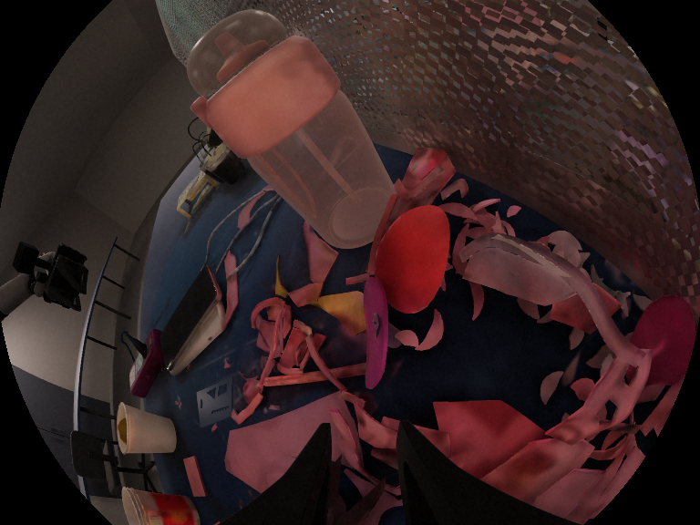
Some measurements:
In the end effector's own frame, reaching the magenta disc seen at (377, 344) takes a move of 0.4 inches to the right, 0.3 inches up and 2.2 inches forward.
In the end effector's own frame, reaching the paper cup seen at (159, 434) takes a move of 10.0 inches to the left, 7.2 inches down and 3.6 inches forward.
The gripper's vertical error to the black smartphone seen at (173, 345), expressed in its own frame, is 3.3 inches down.
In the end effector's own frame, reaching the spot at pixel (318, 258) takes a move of 1.4 inches to the left, 1.5 inches up and 6.5 inches forward.
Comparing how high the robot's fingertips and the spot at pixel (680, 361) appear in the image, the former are lower.
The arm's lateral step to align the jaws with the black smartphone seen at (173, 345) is 9.8 inches to the left.
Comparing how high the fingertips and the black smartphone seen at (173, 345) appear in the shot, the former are lower.
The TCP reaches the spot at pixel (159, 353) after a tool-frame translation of 11.9 inches to the left, 4.5 inches down and 7.5 inches forward.
